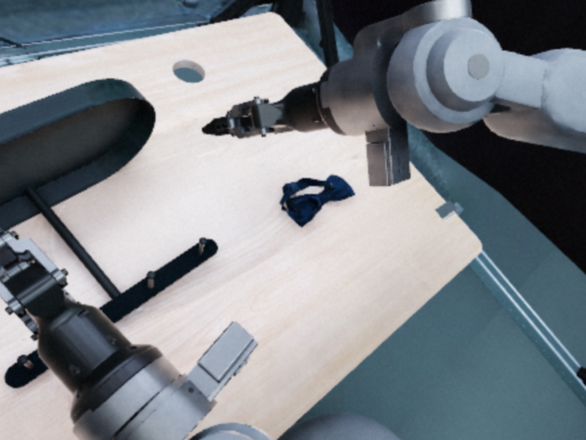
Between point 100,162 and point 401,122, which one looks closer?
point 401,122

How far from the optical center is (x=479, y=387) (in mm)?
1375

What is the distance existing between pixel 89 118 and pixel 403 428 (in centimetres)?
109.1

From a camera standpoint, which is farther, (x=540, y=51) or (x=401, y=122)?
(x=540, y=51)

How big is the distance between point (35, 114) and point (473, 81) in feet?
1.300

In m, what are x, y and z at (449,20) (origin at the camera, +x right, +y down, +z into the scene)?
(0.123, -0.157, 0.358)

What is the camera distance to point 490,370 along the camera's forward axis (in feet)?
4.649

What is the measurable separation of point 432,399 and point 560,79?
1142 millimetres

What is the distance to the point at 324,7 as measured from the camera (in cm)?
163.5

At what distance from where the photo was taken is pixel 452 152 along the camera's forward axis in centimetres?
182.5

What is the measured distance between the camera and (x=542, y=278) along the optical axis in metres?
1.682

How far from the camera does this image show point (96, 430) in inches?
12.58

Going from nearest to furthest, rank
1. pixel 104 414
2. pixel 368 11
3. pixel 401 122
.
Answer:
1. pixel 104 414
2. pixel 401 122
3. pixel 368 11

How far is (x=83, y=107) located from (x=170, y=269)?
20.1 centimetres

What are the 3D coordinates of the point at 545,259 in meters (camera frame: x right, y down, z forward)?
(0.957, 0.150, 1.735)

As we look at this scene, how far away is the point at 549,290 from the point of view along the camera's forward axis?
1662 millimetres

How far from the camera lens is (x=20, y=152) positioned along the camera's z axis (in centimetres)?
51.1
